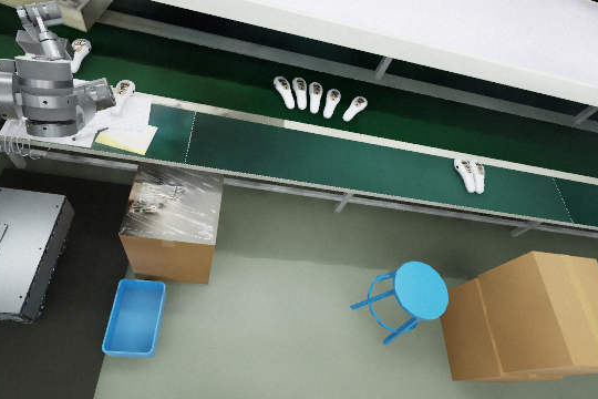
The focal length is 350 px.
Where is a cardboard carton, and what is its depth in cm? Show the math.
Position in the image: (155, 259)
Edge pixels: (127, 256), (211, 265)
Apparent span = √((211 − 127)² + (265 − 256)²) = 84 px
Real span ≈ 38.2 cm
Distance from the camera = focal length × real span / apparent span = 350 × 38.2 / 84 = 159.2 cm
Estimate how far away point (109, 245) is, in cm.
194.6
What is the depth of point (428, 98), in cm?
210.0
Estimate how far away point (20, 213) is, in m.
1.511
